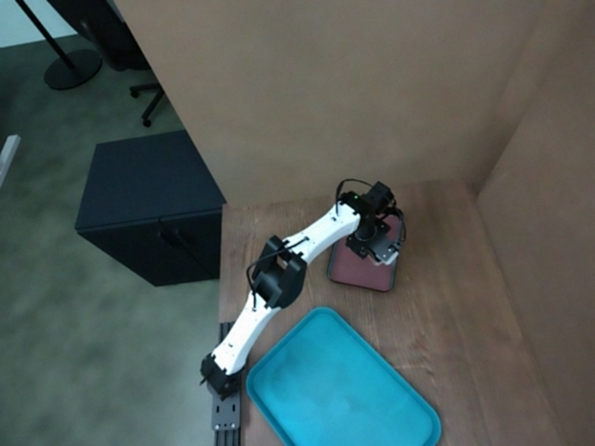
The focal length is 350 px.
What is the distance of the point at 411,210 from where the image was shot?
43.01 inches

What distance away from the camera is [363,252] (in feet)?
3.033

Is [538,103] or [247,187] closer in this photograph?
[538,103]

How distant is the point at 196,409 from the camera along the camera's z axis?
5.158 feet

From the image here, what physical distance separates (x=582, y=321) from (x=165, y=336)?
5.457ft

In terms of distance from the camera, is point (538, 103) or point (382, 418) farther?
point (382, 418)

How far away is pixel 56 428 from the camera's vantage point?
5.274 ft

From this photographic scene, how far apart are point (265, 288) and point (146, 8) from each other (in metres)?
0.552

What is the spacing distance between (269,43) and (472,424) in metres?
0.941

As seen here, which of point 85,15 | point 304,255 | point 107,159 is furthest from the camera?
point 85,15

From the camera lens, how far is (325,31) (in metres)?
0.672

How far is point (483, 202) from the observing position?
1019 mm

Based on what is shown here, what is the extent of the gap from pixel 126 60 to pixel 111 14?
1.223ft

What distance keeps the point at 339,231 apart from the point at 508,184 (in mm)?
466

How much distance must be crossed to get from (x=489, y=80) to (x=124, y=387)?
188.1 centimetres

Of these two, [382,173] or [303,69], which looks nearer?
[303,69]

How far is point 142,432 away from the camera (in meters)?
1.554

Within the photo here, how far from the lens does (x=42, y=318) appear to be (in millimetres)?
1887

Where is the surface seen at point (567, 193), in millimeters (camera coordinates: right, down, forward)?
(514, -57, 667)

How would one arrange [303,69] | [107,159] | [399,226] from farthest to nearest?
[107,159] → [399,226] → [303,69]

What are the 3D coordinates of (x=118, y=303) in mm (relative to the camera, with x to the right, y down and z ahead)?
(-958, 432, 1872)

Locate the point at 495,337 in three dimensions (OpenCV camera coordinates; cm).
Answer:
(50.2, 29.0, 88.8)

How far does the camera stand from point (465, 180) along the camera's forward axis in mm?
1120
